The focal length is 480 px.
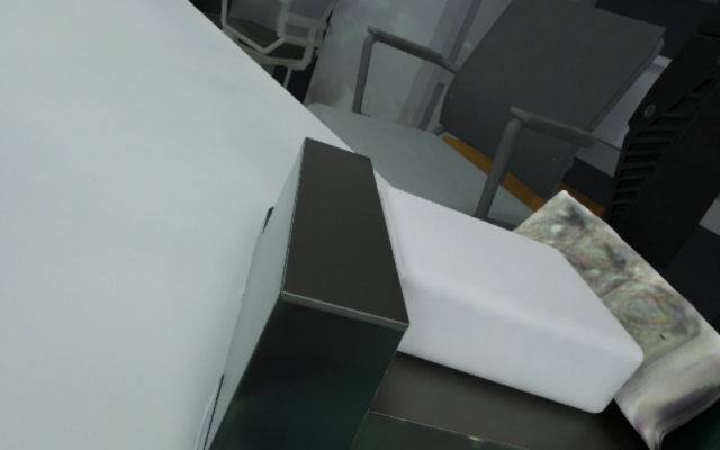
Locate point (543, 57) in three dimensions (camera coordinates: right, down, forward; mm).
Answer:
(456, -414, 1201)

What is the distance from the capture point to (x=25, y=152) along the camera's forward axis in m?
0.164

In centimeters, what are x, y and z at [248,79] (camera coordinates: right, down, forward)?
(-8.6, -11.2, 37.2)

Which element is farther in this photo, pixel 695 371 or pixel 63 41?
pixel 63 41

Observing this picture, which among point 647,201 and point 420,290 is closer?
point 420,290

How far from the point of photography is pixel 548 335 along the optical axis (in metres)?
0.094

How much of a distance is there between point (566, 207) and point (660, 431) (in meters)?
0.072

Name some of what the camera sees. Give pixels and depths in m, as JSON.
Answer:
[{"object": "white rectangular block", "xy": [504, 285], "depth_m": 0.099}]

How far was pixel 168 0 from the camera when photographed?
1.869ft

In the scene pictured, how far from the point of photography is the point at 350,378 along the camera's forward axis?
7.4 centimetres

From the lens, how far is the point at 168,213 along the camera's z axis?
0.536 ft

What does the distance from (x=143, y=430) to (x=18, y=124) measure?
0.471ft

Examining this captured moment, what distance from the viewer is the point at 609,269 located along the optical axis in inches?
4.96

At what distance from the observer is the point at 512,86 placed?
4.050 ft

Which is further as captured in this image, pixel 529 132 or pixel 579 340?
pixel 529 132

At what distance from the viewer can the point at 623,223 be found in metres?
0.168

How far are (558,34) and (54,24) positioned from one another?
117.2 cm

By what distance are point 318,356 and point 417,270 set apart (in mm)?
28
